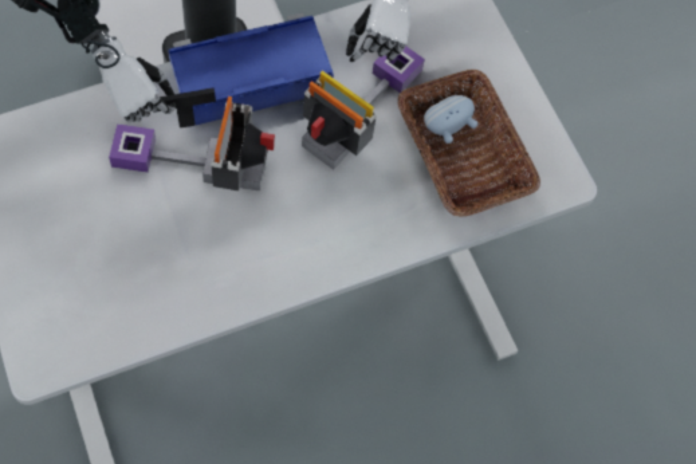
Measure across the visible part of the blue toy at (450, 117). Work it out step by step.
True size: about 10.2 cm
Endpoints: (430, 130), (473, 104)
Size in the image = sqrt((473 - 430)^2 + (130 - 104)^2) = 50 px
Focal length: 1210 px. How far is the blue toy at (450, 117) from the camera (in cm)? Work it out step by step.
Distance = focal length * true size / size in the image = 1210 * 10.2 / 50 = 246.8 cm
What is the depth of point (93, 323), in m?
2.273
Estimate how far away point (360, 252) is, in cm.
234.5
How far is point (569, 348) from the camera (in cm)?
305.8
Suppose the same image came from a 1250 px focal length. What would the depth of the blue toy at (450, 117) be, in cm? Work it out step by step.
Distance = focal length * true size / size in the image = 1250 * 10.2 / 50 = 255.0 cm
